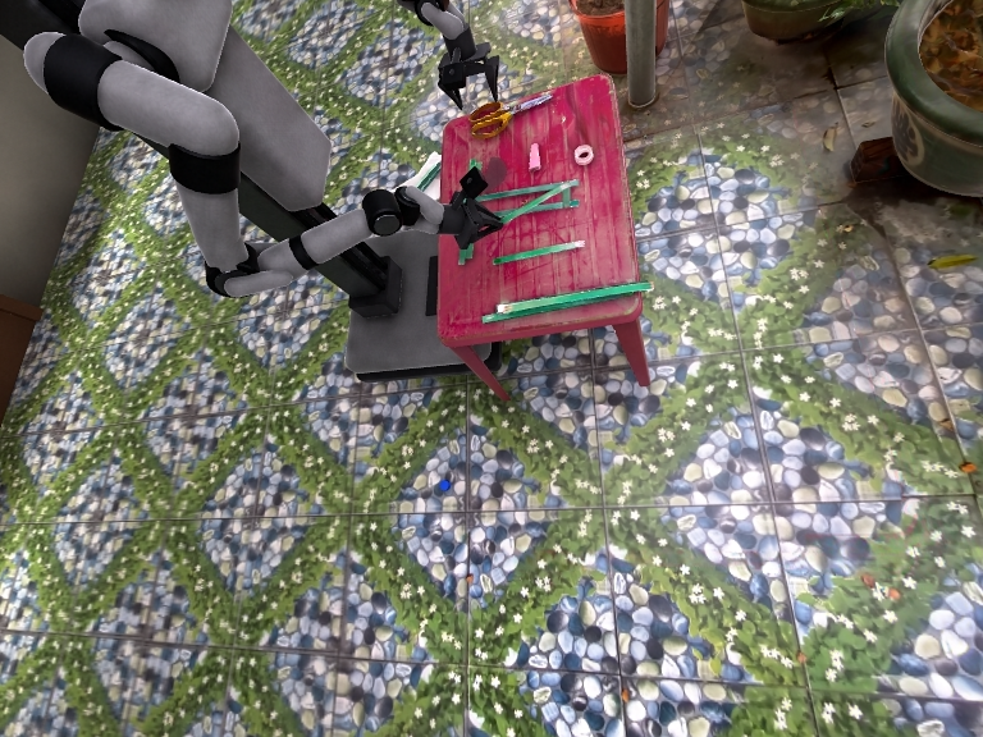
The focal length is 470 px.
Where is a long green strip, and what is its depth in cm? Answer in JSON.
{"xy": [613, 292], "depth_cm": 90.1}
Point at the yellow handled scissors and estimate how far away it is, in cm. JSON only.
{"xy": [517, 109], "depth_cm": 113.0}
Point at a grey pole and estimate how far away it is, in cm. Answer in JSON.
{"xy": [645, 62], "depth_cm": 146.4}
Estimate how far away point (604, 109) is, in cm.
105.8
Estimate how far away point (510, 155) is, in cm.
110.8
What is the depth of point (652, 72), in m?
1.508
